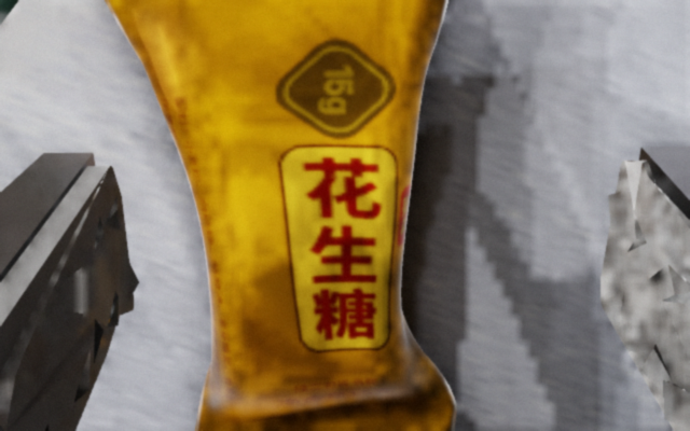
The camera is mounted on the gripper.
how far is pixel (334, 123) in front of gripper along the direction its pointing Roughly 0.9 inches
how far is pixel (202, 155) in front of gripper along the direction its pointing Roughly 0.9 inches
how far is pixel (551, 67) in front of gripper along the direction its pointing Roughly 1.7 inches
